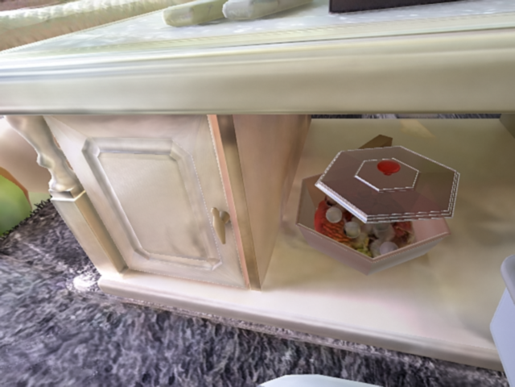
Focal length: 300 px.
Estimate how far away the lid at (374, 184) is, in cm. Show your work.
Actual span: about 23.2 cm
Edges: (320, 188), (458, 180)
Span in pixels = sqrt((458 - 320)^2 + (188 - 180)^2) = 138 px
Depth = focal length * actual span / span in pixels = 300 * 23.2 / 138 = 50.4 cm
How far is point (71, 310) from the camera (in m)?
0.556
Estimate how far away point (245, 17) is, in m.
0.320
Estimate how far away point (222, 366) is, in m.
0.448
